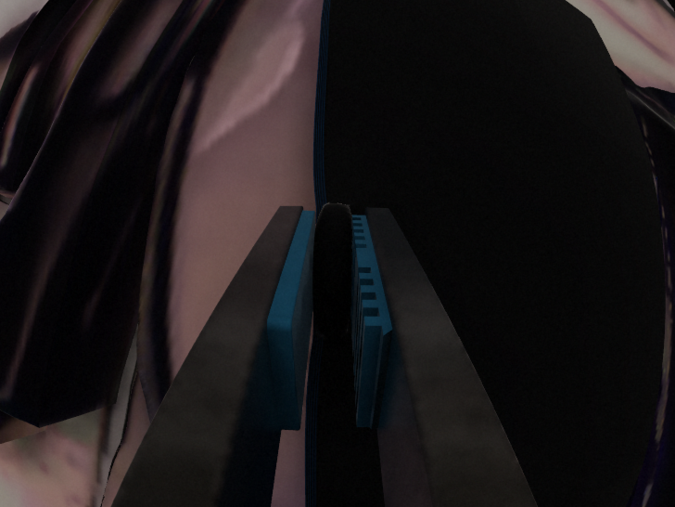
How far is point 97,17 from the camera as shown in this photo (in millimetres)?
231

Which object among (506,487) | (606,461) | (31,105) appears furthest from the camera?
(31,105)

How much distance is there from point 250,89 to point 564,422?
0.744 ft

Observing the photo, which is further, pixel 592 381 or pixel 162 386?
pixel 162 386

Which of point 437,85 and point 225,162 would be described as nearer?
point 437,85

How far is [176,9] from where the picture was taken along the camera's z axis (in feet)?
0.511

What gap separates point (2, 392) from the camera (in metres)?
0.112

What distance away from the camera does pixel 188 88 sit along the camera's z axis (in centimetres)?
16.9

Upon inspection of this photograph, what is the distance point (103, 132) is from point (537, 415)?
236mm

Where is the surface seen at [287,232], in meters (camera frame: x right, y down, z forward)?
(-0.009, -0.004, 0.065)

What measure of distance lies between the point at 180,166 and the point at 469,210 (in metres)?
0.140

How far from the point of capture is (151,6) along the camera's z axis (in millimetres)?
157

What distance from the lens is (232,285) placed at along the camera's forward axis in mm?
46

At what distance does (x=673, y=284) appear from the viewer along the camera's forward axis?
17.3cm

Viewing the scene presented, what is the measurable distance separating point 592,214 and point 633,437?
0.428 feet

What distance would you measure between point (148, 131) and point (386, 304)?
0.188m

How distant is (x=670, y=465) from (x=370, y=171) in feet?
1.082

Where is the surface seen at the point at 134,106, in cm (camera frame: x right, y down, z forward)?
(-10.9, -7.9, 15.1)

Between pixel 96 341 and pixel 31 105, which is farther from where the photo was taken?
pixel 31 105

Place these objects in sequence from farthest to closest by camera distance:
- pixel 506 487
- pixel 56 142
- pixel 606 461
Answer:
pixel 56 142
pixel 606 461
pixel 506 487

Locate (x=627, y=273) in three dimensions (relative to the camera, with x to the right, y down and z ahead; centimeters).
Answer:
(15.3, 1.0, 13.6)

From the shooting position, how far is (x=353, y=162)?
10.9cm

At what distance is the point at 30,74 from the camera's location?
195 millimetres
